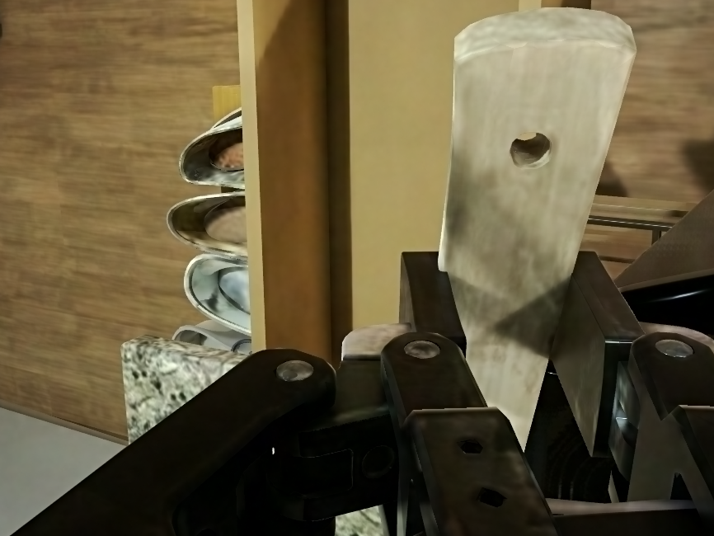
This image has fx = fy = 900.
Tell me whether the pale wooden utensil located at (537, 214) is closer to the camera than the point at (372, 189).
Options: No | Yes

Yes

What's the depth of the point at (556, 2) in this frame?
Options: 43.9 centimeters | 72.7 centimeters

43.9 centimeters

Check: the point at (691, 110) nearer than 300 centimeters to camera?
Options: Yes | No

Yes

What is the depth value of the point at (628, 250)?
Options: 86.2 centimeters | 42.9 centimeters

86.2 centimeters

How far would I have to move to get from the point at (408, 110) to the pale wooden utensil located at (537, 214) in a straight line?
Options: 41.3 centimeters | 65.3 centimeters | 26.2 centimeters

41.3 centimeters

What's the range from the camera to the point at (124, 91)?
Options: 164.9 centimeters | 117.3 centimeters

164.9 centimeters

